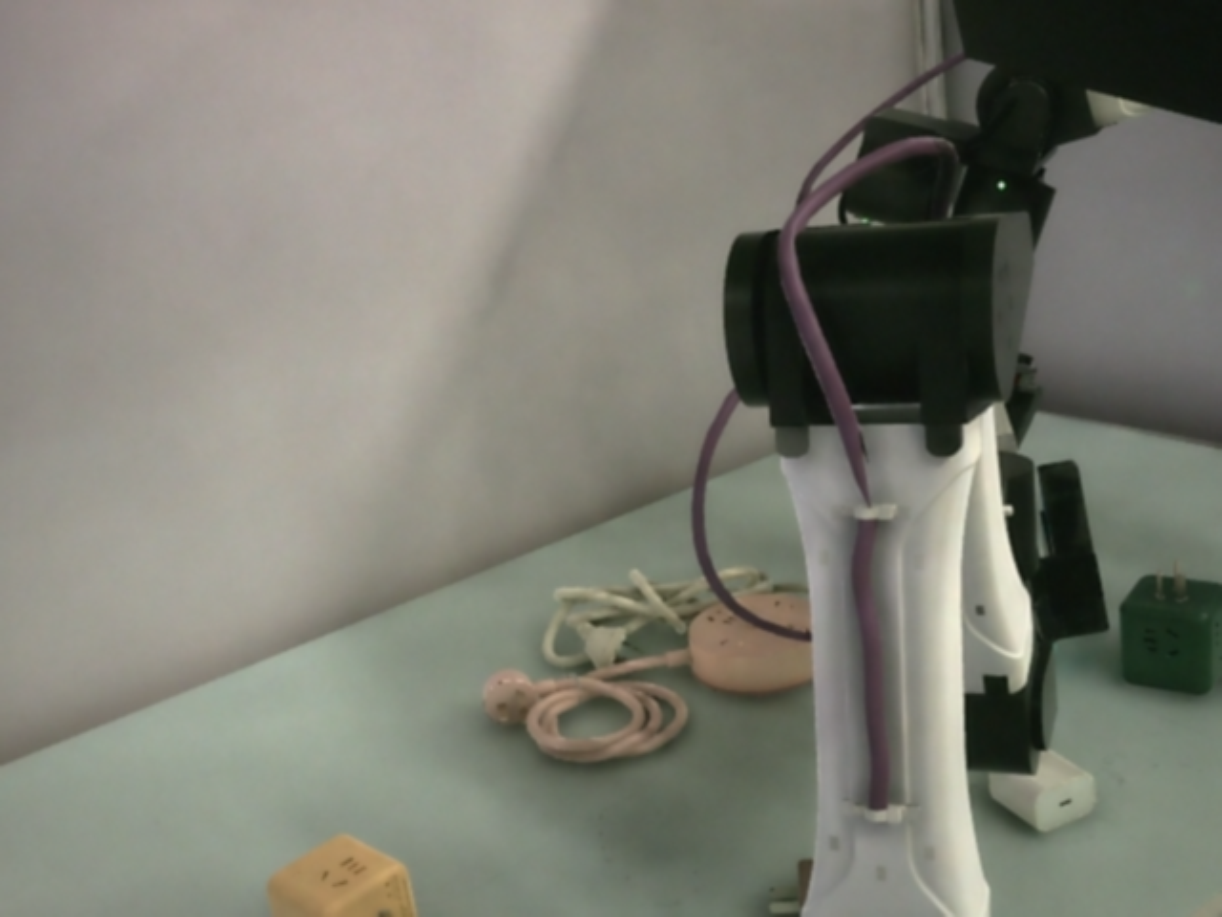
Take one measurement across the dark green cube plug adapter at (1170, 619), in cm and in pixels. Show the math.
True span ≈ 7.6 cm
Opposite edges: (1170, 576), (1170, 691)
Span in pixels = 691 − 576 = 115 px
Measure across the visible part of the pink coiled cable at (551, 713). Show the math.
True span ≈ 14.0 cm
Opposite edges: (483, 705), (679, 730)
Span in pixels = √((679 − 483)² + (730 − 705)²) = 198 px
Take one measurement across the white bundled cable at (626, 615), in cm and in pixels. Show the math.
True span ≈ 12.5 cm
Opposite edges: (544, 637), (699, 597)
Span in pixels = √((699 − 544)² + (637 − 597)²) = 160 px
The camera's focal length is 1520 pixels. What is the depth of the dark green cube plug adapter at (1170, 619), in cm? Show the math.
Depth = focal length × true span / span in pixels = 1520 × 7.6 / 115 = 100.5 cm
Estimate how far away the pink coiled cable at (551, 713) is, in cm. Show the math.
Depth = focal length × true span / span in pixels = 1520 × 14.0 / 198 = 107.5 cm
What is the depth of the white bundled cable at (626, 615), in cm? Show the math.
Depth = focal length × true span / span in pixels = 1520 × 12.5 / 160 = 118.8 cm
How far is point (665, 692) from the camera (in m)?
1.060
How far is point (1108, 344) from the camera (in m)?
1.498
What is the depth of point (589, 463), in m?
1.406
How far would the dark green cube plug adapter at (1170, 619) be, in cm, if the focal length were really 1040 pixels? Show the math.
Depth = focal length × true span / span in pixels = 1040 × 7.6 / 115 = 68.7 cm
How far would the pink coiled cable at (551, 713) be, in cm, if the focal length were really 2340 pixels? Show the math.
Depth = focal length × true span / span in pixels = 2340 × 14.0 / 198 = 165.5 cm
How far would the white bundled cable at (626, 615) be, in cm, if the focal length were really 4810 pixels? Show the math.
Depth = focal length × true span / span in pixels = 4810 × 12.5 / 160 = 375.8 cm
